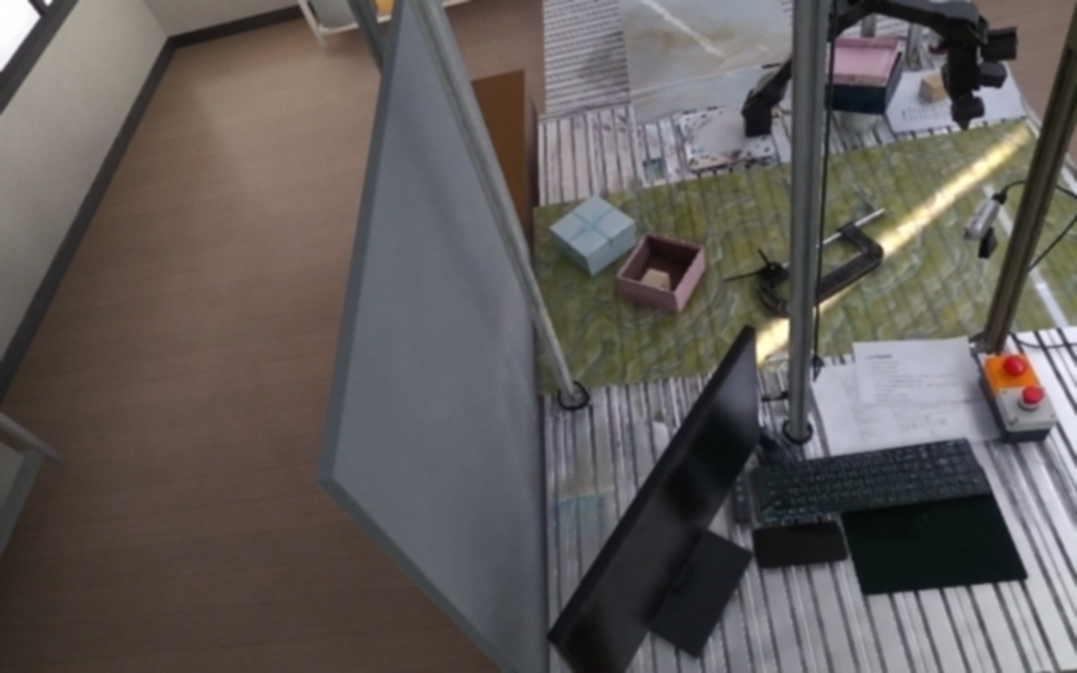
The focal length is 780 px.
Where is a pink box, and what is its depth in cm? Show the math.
Location: (666, 254)
Opposite edges: (626, 261), (696, 281)
Size in the image = sqrt((696 - 626)**2 + (281 - 261)**2) = 73 px
Real size ~ 16.5 cm
Depth = focal length * real size / size in the image = 780 * 16.5 / 73 = 176.3 cm
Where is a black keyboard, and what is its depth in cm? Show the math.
Location: (950, 463)
Opposite edges: (757, 494), (979, 465)
Size in the image = sqrt((979 - 757)**2 + (494 - 465)**2) = 224 px
Real size ~ 38.5 cm
Depth = focal length * real size / size in the image = 780 * 38.5 / 224 = 134.1 cm
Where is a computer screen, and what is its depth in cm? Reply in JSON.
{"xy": [664, 541], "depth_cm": 114.0}
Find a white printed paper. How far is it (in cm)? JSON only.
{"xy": [905, 426], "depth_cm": 146.6}
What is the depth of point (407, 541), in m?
0.84
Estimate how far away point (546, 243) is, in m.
1.99
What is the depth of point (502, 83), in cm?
254.5
